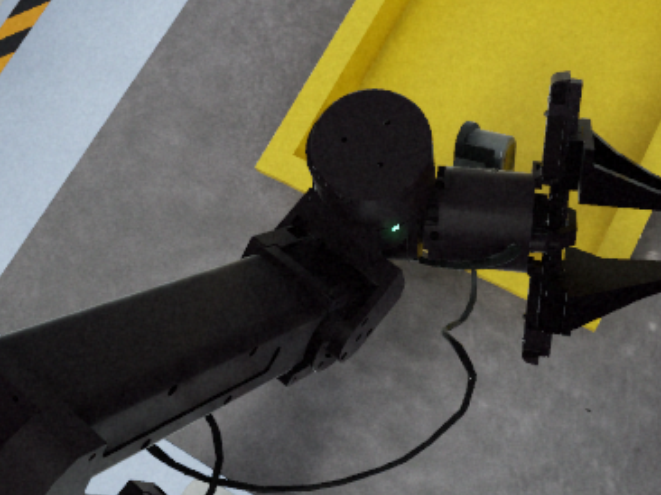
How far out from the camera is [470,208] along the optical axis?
0.519m

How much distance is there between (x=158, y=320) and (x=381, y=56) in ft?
1.528

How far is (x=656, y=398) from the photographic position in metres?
0.700

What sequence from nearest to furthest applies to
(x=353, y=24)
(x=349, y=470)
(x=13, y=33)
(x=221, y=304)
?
(x=221, y=304) < (x=349, y=470) < (x=353, y=24) < (x=13, y=33)

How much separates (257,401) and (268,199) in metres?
0.168

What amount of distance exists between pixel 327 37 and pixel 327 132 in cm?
37.7

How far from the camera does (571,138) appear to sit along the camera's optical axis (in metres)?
0.503

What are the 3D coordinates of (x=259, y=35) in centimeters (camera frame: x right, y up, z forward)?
(-6.4, 19.0, 84.6)

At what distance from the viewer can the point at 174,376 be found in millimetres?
388

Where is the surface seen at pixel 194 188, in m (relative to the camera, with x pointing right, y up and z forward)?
(-0.116, 0.050, 0.809)

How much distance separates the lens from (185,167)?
2.678 feet

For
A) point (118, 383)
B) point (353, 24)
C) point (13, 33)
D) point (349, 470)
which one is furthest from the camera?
point (13, 33)

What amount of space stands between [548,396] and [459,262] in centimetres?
23.8

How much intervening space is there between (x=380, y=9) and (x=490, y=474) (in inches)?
14.76

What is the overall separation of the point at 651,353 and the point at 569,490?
11.9 cm

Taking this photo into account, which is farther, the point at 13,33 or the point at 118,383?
the point at 13,33

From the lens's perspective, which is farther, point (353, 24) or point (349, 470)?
point (353, 24)

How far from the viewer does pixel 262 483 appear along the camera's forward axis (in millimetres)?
724

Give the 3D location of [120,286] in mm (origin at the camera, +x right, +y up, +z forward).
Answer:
(-174, -32, 791)

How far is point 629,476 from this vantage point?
687 mm

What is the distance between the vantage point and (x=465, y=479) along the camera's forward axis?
70.3 cm

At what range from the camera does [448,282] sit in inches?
29.54

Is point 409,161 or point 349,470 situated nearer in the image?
point 409,161
